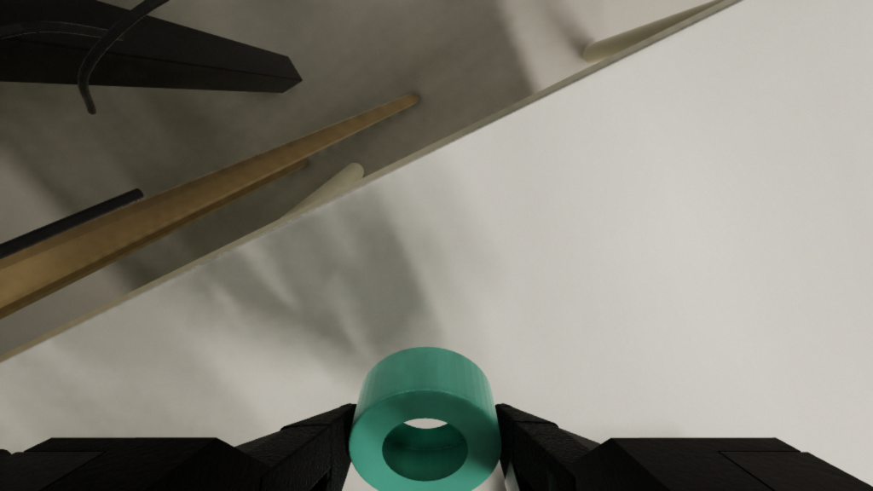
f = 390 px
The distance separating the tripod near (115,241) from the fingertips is 8.3 inches.
